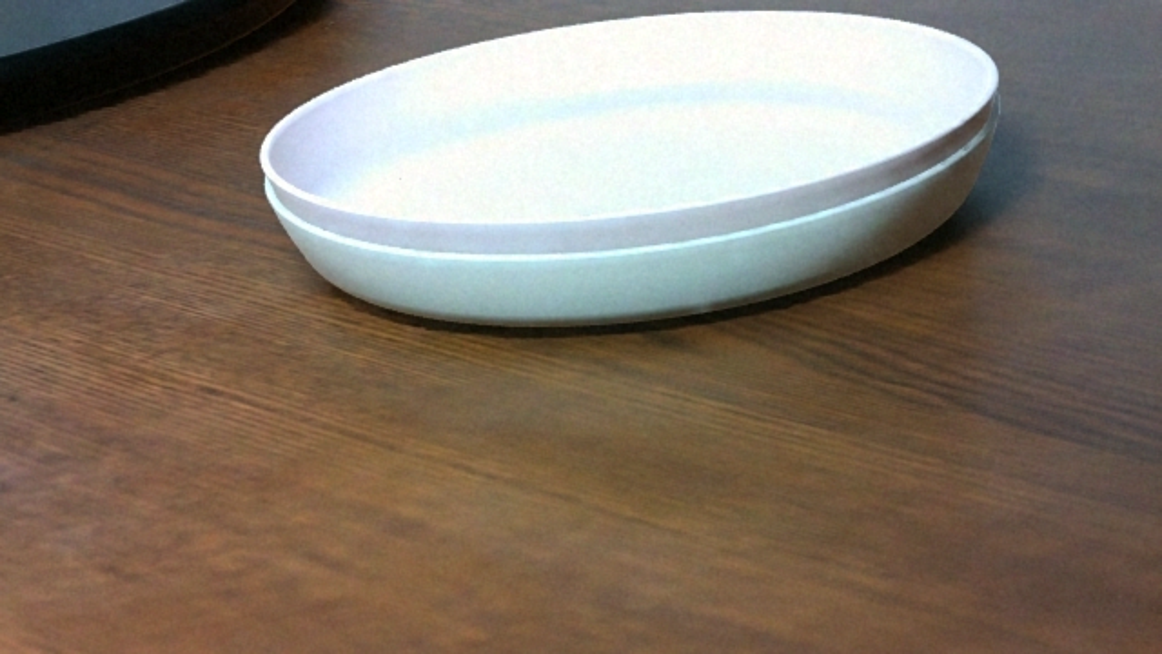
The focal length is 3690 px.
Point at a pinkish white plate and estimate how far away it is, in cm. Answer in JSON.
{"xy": [845, 100], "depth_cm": 97.3}
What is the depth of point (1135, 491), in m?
0.733
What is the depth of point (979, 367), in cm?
80.6
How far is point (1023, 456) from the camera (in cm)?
75.6
